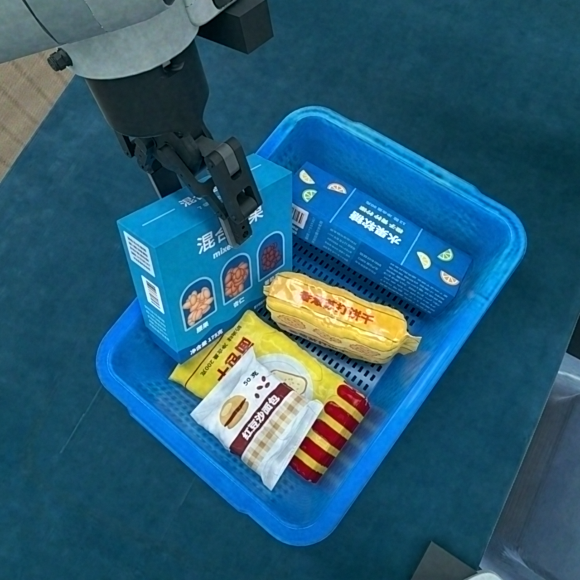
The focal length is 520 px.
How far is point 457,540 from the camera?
495 mm

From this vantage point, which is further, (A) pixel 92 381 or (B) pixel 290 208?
(A) pixel 92 381

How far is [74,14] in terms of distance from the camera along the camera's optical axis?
0.196 metres

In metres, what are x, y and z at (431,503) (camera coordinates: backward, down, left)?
(-0.507, 0.206, -0.136)

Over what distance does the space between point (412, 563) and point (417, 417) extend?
13.5 cm

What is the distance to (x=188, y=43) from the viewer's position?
1.029 feet

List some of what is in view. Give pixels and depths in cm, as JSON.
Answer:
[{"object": "yellow snack pack", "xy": [359, 339], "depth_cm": 47.4}, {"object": "white snack packet", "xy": [273, 437], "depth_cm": 45.7}, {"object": "blue box", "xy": [345, 209], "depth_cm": 52.6}]

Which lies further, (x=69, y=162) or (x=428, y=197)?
(x=69, y=162)

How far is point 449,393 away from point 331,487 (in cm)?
16.6

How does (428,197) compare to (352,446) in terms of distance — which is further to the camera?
(428,197)

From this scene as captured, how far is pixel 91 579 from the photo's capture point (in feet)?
1.744

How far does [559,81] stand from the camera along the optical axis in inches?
24.41

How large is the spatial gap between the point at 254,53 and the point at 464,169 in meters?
0.317

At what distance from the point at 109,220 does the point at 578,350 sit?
0.722 m

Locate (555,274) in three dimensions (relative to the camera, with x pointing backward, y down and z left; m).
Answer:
(-0.554, -0.017, -0.280)

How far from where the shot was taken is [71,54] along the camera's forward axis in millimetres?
299

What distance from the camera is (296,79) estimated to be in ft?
2.214

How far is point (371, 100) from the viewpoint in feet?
2.131
